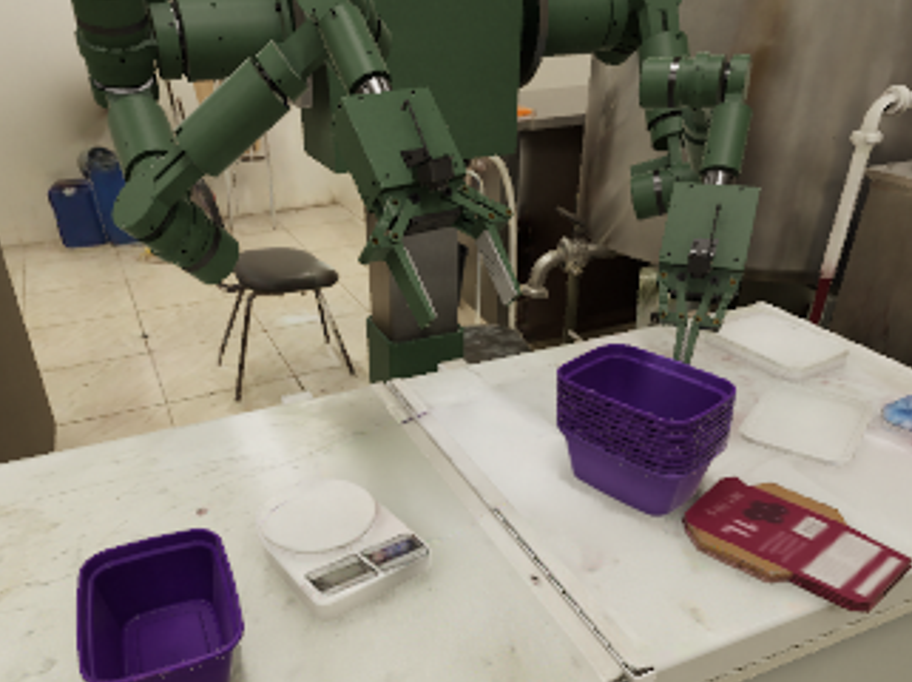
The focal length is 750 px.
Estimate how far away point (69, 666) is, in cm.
65.7
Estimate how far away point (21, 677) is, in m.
0.65
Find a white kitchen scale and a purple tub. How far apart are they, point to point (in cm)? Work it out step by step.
White kitchen scale: at (330, 566), depth ≈ 71.8 cm
Purple tub: at (688, 393), depth ≈ 82.1 cm
Gap across the image ≈ 41.6 cm
Depth gap = 82.1 − 71.8 = 10.3 cm
Straight-line distance = √(gap across the image² + depth gap²) = √(41.6² + 10.3²) = 42.9 cm
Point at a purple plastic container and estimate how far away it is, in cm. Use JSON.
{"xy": [140, 655], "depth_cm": 66.1}
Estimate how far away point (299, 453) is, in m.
0.94
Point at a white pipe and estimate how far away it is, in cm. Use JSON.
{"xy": [896, 100], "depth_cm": 132.8}
